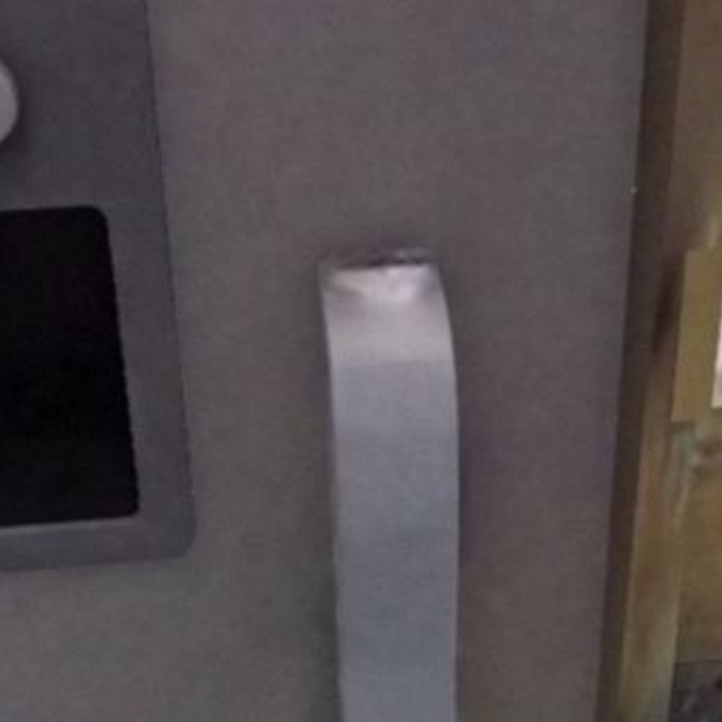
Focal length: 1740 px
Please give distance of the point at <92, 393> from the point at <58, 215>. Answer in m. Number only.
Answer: 0.051
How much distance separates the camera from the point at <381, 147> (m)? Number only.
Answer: 0.358
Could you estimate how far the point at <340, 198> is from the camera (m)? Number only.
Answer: 0.363
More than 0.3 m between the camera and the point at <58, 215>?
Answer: Yes.
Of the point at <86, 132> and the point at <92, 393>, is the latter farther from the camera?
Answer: Yes.
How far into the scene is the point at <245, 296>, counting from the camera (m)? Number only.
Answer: 0.374
